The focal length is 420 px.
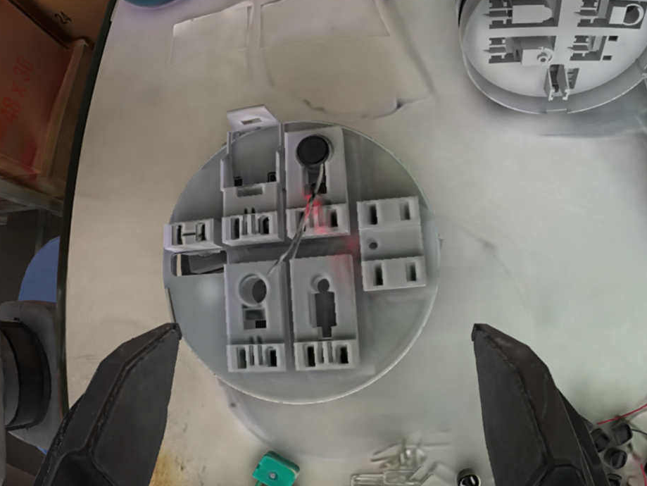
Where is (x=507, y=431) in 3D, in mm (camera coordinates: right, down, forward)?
(40, 42, 79)

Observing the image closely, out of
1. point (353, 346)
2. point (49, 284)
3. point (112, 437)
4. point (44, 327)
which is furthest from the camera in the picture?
point (49, 284)

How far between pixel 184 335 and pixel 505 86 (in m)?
0.20

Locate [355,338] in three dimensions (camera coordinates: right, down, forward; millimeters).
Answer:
(10, 31, 132)

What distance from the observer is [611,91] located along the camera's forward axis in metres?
0.18

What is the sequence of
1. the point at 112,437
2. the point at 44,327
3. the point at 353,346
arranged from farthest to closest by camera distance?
the point at 44,327 > the point at 353,346 > the point at 112,437

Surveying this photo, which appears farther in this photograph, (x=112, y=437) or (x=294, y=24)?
(x=294, y=24)

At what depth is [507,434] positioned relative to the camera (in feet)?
0.26

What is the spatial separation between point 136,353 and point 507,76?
212mm

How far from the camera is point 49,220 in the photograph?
3.397ft

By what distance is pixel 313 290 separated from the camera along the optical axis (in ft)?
0.45

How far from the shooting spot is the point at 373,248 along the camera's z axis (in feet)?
0.46

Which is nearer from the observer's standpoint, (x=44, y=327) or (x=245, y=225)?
(x=245, y=225)

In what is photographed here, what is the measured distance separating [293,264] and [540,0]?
0.16m

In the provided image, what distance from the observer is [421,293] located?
0.14 metres

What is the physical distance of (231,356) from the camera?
137 millimetres

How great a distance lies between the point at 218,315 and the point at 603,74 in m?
0.23

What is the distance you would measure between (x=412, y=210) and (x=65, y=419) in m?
0.12

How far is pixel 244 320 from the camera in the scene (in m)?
0.14

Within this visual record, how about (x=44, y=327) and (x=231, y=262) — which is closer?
(x=231, y=262)

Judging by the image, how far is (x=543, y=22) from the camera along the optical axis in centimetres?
16.1

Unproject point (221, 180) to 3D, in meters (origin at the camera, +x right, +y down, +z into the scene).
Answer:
(-0.038, -0.023, 0.149)

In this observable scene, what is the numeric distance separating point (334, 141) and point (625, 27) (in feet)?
0.52
